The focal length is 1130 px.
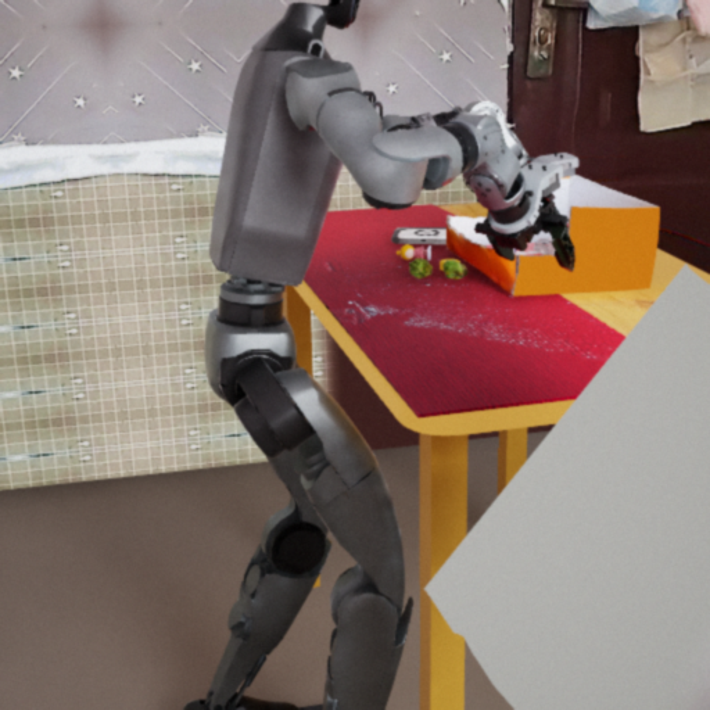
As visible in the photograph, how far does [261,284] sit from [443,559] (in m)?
0.438

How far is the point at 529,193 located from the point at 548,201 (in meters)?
0.399

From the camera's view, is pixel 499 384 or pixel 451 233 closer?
pixel 499 384

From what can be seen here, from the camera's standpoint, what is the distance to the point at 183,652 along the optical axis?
2075 millimetres

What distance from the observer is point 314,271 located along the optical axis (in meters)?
1.744

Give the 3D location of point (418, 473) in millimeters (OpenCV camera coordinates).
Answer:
(155, 291, 2775)

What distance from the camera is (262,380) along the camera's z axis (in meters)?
1.448

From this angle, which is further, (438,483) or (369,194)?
(438,483)

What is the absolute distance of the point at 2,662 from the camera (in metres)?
2.057

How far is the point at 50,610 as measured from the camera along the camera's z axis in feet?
7.274

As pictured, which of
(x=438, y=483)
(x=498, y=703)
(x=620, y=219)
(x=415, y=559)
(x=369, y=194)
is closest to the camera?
(x=369, y=194)

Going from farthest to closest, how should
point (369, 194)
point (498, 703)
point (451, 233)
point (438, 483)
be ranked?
point (498, 703) > point (451, 233) > point (438, 483) > point (369, 194)

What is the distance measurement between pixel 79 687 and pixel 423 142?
1261 millimetres

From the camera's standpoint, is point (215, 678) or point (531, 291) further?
point (215, 678)

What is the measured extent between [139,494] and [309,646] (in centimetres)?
77.7

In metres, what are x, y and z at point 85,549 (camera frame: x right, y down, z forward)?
(-0.583, 0.421, 2.446)

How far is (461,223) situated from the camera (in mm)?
1835

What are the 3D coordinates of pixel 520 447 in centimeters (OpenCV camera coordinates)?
(33.7, 18.8, 230.1)

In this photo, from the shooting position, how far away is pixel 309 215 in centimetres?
141.7

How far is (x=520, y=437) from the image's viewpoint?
7.524 ft

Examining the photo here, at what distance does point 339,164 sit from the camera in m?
1.418

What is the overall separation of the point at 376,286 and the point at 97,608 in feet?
3.227

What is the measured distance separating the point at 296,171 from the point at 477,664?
104.2cm
